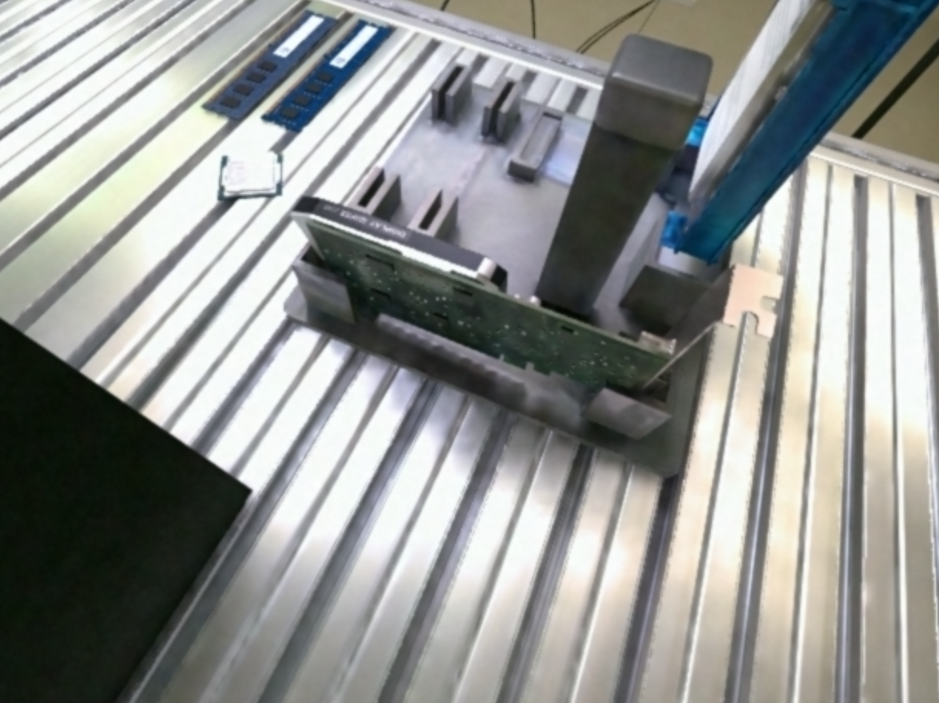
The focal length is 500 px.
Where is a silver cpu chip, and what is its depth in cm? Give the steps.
Position in the image: (238, 176)
Endpoints: (219, 177), (282, 173)
Size in pixels = √((282 − 219)² + (177 − 173)²) = 63 px
Actual size ≈ 3.7 cm
Distance from the camera = focal length × actual size / size in pixels = 500 × 3.7 / 63 = 29.4 cm
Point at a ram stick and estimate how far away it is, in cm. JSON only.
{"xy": [330, 73], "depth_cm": 36.7}
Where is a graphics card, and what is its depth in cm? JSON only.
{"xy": [383, 252], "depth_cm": 19.1}
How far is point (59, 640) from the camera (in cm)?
14.0
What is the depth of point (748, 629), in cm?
21.5
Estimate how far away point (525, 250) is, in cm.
28.8
